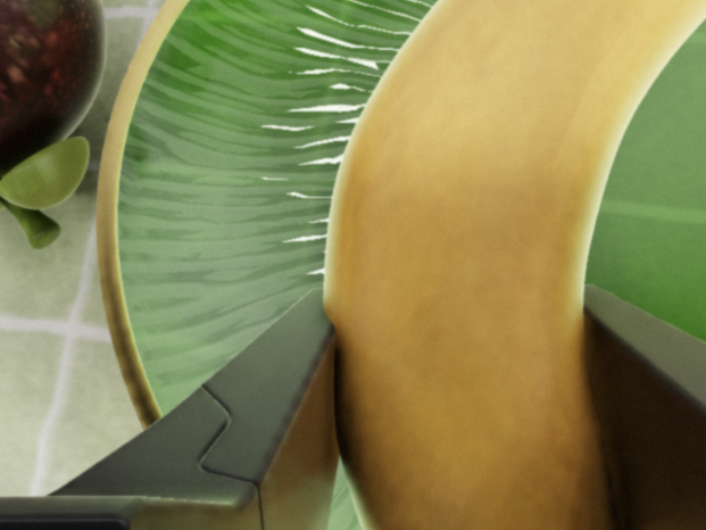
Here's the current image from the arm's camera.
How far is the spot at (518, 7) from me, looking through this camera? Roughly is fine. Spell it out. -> ten centimetres
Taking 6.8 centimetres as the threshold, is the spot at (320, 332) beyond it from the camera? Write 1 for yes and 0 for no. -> 1
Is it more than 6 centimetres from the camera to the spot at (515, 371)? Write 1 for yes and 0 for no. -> 1
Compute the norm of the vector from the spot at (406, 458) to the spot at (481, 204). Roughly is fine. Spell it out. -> three centimetres
